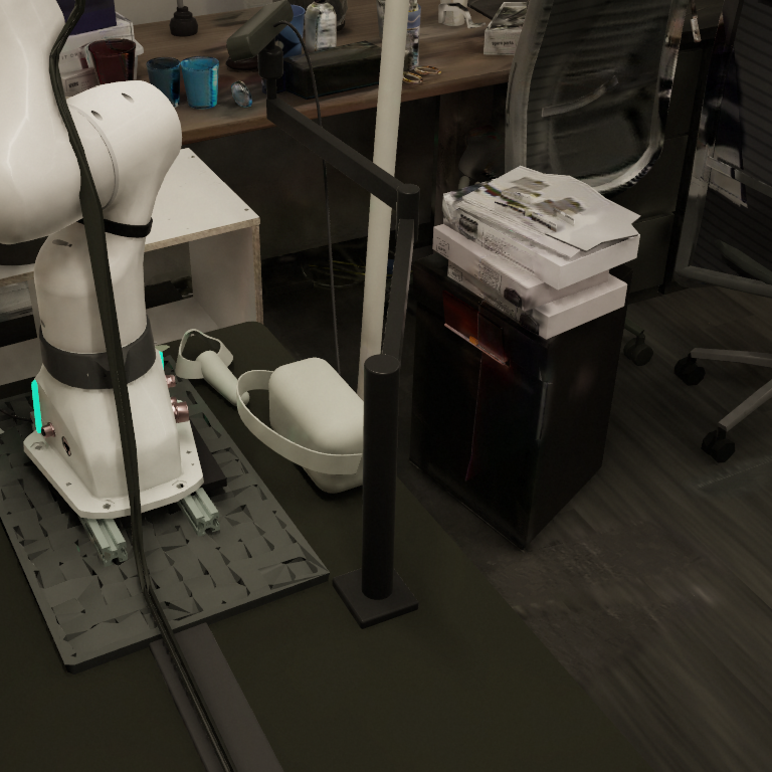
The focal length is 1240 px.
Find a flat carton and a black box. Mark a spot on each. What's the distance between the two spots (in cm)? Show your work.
Flat carton: at (524, 286), depth ≈ 222.6 cm
Black box: at (526, 394), depth ≈ 237.6 cm
Offset in the image plane ≈ 19.6 cm
Depth offset = 237.6 - 222.6 = 15.0 cm
Distance = √(offset in the image plane² + depth offset²) = √(19.6² + 15.0²) = 24.7 cm
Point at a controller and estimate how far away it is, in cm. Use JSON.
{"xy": [217, 368], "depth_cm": 153.1}
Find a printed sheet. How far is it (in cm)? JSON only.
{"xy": [582, 220], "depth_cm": 229.4}
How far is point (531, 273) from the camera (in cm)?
225.8
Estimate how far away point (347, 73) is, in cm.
256.5
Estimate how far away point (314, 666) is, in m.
1.175
